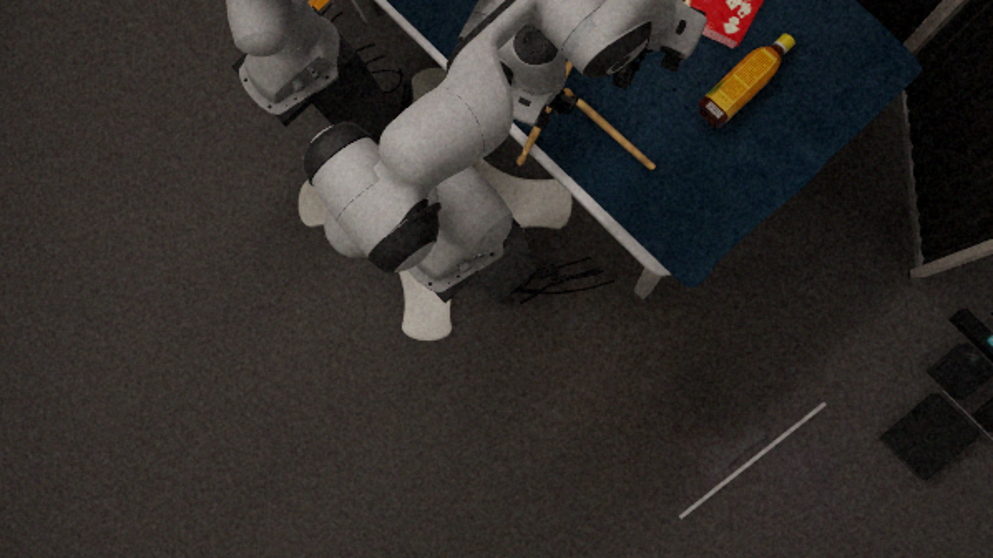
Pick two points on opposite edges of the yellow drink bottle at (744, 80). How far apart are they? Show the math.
Real size ≈ 18.9 cm
Endpoints: (705, 120), (781, 44)
Size in pixels = √((781 − 705)² + (120 − 44)²) = 107 px
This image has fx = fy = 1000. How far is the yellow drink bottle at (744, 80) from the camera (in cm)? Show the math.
Distance = focal length × real size / size in pixels = 1000 × 18.9 / 107 = 176.6 cm
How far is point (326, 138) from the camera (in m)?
1.32
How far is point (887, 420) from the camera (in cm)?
246.7
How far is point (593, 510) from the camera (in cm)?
259.2
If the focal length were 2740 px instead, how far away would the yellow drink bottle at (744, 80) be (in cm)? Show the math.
Distance = focal length × real size / size in pixels = 2740 × 18.9 / 107 = 484.0 cm
